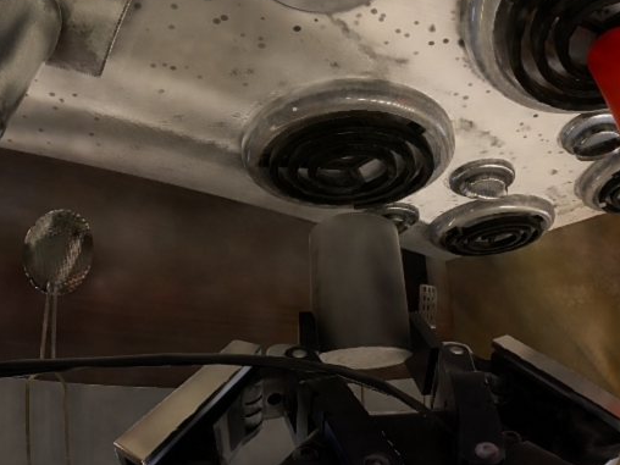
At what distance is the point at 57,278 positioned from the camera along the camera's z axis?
0.154m

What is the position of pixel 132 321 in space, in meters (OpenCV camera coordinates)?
(-0.114, 0.056, 0.221)

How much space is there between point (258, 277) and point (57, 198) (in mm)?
161

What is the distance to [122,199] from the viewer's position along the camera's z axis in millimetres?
241

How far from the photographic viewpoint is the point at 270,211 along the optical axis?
1.055 feet

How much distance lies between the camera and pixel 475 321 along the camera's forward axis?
0.424 meters

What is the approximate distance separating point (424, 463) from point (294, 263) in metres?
0.255

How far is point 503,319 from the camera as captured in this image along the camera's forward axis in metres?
0.396

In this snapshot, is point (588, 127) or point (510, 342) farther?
point (588, 127)

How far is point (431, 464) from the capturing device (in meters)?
0.069

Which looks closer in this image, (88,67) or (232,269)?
(88,67)

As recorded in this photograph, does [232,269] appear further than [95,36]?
Yes

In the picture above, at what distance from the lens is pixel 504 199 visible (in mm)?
296

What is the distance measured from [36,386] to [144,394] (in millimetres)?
63

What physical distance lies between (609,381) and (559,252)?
15.0cm

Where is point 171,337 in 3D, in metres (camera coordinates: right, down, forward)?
(-0.092, 0.069, 0.234)

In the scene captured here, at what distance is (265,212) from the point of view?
318 mm
